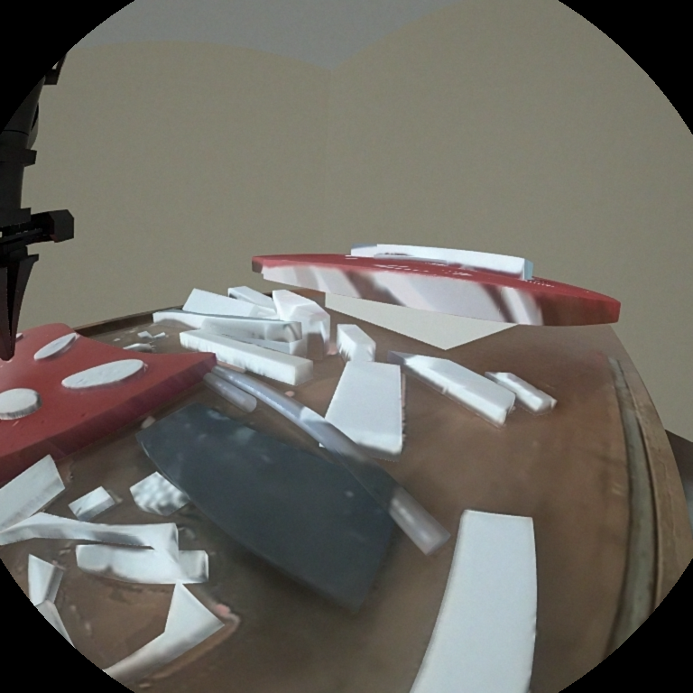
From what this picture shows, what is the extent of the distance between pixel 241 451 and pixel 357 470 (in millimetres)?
47

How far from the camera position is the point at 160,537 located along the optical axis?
56mm

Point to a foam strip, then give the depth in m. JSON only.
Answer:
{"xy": [464, 389], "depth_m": 0.152}

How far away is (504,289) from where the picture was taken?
11.7 cm

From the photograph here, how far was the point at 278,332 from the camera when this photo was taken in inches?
7.61

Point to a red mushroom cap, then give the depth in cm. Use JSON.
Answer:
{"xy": [388, 275], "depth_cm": 14.1}

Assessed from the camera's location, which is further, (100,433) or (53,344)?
(53,344)

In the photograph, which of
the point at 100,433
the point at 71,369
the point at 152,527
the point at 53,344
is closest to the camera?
the point at 152,527

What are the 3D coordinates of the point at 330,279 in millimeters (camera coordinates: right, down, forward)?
(-10, -41, 168)

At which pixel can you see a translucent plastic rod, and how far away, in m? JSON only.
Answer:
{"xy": [375, 476], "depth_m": 0.080}

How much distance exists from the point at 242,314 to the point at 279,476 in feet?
0.622

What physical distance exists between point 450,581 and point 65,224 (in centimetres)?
31.9

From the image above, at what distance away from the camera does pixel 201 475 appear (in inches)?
3.29

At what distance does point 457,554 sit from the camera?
62mm

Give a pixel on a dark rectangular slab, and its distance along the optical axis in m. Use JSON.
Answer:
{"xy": [309, 507], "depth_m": 0.077}

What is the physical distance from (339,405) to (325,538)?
0.238 feet

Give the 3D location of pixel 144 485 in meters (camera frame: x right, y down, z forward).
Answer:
(-0.076, 0.052, 0.077)

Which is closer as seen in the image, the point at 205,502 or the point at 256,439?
the point at 205,502

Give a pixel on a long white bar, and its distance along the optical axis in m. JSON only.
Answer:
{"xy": [494, 613], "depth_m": 0.041}

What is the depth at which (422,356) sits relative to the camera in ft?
0.650

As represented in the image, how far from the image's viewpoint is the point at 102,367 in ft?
0.426

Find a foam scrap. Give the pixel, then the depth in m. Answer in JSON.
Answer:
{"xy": [181, 616], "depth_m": 0.037}

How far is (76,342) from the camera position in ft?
0.544
